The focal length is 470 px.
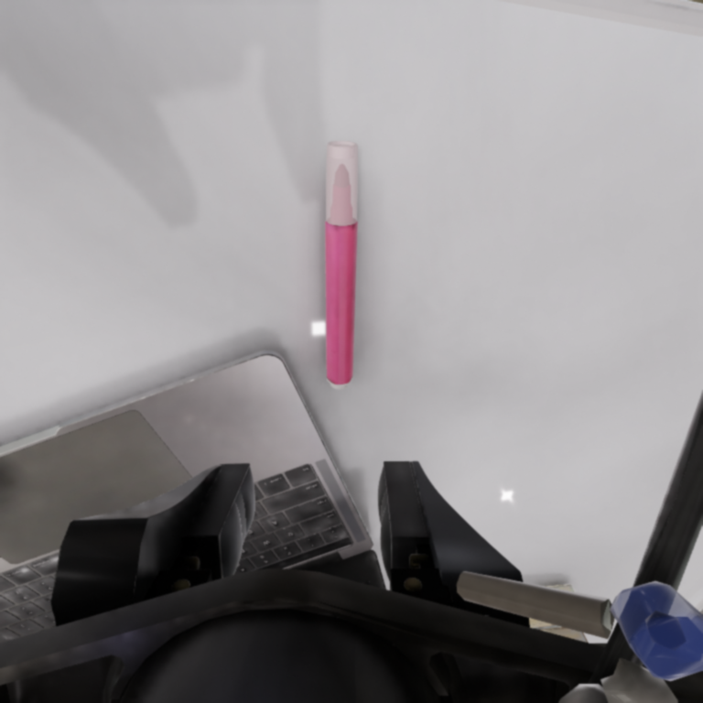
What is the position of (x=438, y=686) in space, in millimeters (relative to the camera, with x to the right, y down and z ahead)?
(14, 55, 77)

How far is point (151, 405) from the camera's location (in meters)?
0.248

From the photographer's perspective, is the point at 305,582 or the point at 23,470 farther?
the point at 23,470

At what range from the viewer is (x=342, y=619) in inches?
2.95

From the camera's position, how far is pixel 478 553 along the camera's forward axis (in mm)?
113

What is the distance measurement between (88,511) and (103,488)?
23 mm

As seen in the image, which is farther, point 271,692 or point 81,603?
point 81,603

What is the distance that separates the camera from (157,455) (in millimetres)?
268

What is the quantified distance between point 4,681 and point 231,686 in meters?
0.045

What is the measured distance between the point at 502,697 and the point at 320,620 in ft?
0.129

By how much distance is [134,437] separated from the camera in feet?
0.845

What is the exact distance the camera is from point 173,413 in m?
0.254

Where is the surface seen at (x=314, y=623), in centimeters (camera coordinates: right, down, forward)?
(-0.6, 4.2, 7.2)

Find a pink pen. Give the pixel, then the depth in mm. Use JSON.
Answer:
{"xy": [340, 243], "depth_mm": 213}

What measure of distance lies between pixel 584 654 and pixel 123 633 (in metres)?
0.078

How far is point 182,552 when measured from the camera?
121mm

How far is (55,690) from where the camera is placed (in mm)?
84
